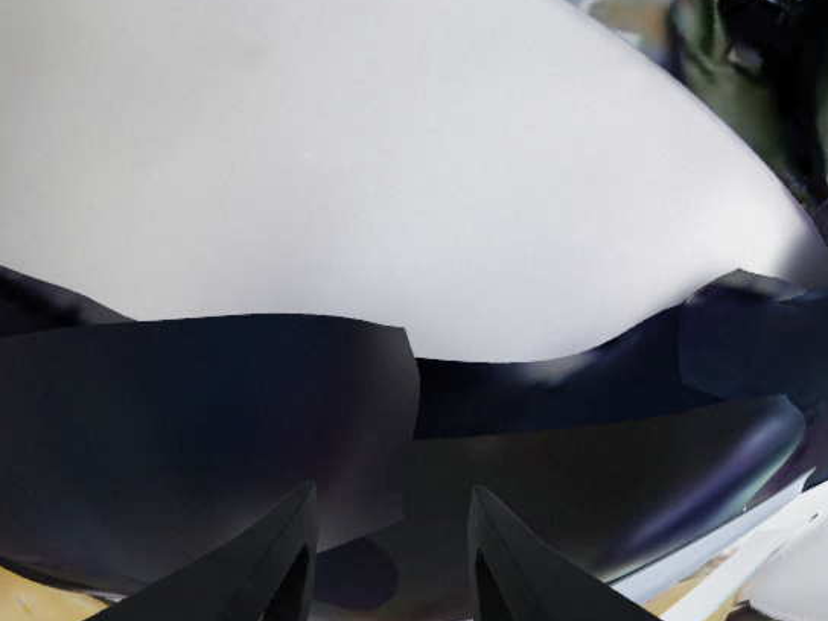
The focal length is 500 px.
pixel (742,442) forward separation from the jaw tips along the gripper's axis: 0.024 m
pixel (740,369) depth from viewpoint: 0.125 m
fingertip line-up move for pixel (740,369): 0.103 m to the right; 0.026 m up
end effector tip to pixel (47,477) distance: 0.120 m
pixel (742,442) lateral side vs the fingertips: Right
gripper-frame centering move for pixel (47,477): 0.118 m to the left; 0.012 m down
